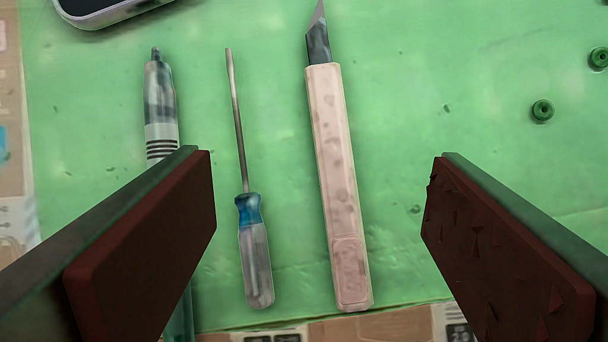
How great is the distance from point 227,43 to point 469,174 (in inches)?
5.26

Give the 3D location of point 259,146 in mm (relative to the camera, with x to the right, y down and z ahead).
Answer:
(-21, -12, 153)

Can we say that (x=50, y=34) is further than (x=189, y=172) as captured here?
Yes

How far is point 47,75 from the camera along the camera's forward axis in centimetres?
15.5

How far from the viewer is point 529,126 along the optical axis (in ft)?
0.501

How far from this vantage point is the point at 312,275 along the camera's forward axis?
15.0cm

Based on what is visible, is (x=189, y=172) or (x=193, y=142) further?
(x=193, y=142)

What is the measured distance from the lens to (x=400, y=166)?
15.3 cm

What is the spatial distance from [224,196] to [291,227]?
3.6cm

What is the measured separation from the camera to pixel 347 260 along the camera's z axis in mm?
138

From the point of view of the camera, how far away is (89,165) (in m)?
0.153

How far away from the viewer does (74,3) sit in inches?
5.75

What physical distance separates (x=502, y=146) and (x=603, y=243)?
6.5 centimetres

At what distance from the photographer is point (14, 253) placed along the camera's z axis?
0.152 meters

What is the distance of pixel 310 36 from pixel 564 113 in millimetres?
128

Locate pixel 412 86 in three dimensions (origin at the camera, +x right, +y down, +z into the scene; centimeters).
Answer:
(5.3, -4.1, 15.4)
